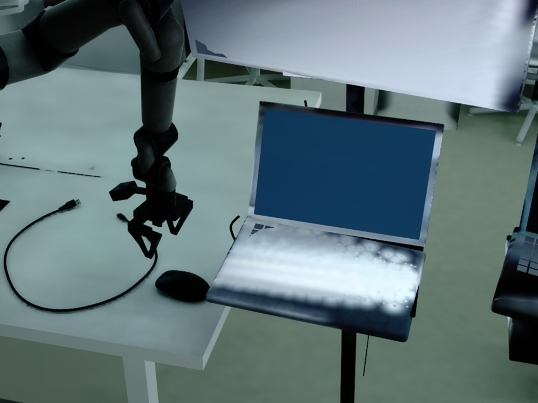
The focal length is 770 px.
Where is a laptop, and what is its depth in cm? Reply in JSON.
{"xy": [304, 189], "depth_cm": 150.5}
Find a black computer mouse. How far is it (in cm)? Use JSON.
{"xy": [170, 279], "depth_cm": 158.4}
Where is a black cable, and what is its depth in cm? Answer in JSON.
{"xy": [69, 206], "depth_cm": 185.7}
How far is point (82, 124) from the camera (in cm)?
225.9
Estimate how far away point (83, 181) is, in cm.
197.5
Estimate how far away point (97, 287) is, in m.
1.607
